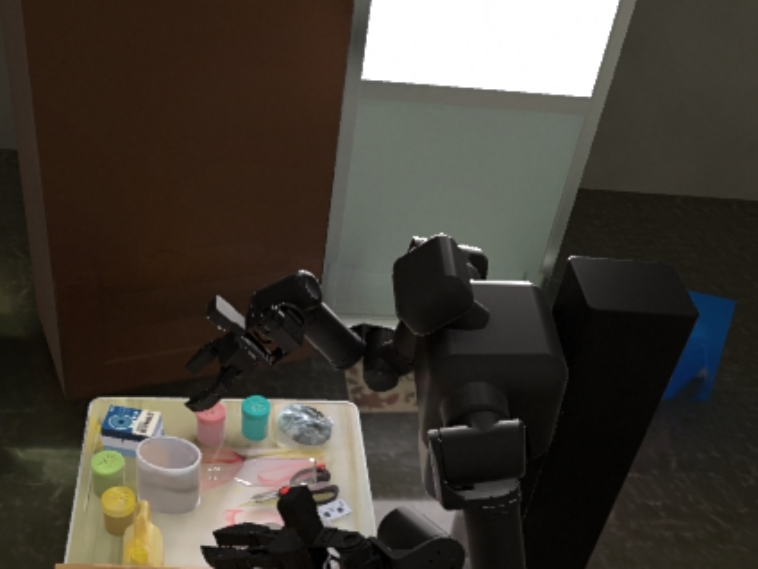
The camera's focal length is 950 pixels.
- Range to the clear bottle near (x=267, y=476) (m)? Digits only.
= 1.92
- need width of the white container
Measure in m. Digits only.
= 0.12
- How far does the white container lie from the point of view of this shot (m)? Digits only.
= 1.82
